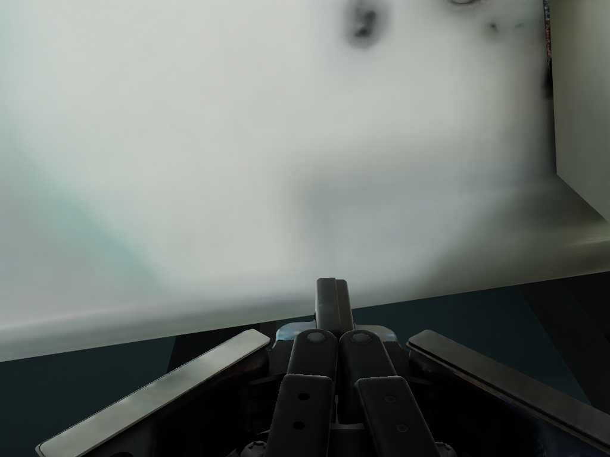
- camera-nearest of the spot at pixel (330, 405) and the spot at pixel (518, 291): the spot at pixel (330, 405)
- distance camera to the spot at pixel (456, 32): 0.334 meters
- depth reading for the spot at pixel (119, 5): 0.323 meters
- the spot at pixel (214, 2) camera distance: 0.323 meters
